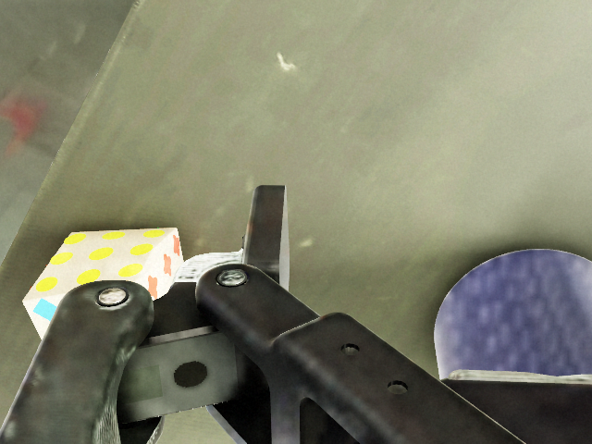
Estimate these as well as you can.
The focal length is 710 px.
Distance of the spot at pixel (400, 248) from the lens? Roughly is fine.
32 centimetres

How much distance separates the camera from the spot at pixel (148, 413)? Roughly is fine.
12 centimetres

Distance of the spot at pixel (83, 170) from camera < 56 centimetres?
yes

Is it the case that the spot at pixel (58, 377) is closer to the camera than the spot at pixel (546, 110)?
yes

